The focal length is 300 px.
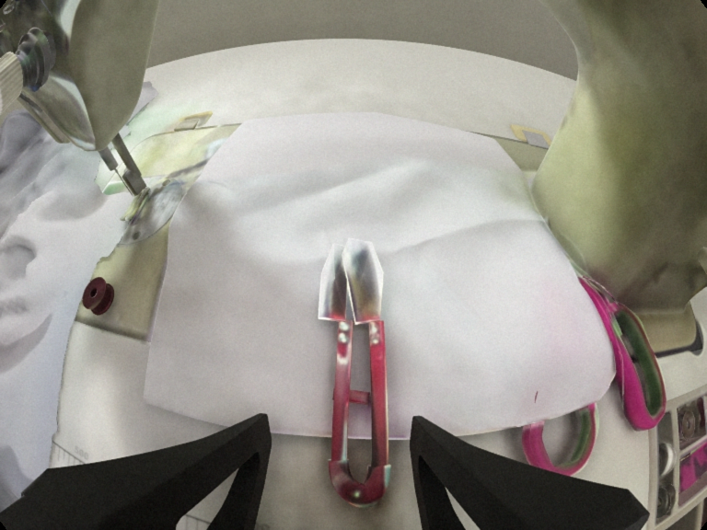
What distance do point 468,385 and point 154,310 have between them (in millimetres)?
152

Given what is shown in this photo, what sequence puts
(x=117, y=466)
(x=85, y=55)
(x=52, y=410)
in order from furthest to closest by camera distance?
(x=52, y=410), (x=85, y=55), (x=117, y=466)

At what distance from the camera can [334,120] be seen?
0.683 feet

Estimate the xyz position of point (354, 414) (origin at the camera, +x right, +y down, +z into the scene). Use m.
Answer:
(0.001, 0.057, 0.105)

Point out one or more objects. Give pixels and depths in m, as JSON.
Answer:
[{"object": "pink handled scissors", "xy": [656, 381], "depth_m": 0.093}, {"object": "dark red bobbin", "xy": [97, 294], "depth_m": 0.124}, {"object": "red thread snips", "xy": [356, 276], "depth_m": 0.127}]

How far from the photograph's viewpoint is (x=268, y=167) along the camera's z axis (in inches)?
6.78

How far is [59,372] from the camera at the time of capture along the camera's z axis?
0.345 feet

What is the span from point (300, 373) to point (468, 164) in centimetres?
15.2

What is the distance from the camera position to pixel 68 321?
0.122 meters

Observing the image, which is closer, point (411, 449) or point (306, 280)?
point (411, 449)

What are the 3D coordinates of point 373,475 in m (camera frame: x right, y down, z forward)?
(0.007, 0.072, 0.085)

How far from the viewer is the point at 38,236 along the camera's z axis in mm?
137

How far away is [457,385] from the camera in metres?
0.109

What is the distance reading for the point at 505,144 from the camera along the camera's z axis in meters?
0.204

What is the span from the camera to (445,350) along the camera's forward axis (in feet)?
0.384

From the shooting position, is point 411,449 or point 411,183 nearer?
point 411,449

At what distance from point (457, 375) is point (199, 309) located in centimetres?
11.8

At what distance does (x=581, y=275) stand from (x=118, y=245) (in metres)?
0.272
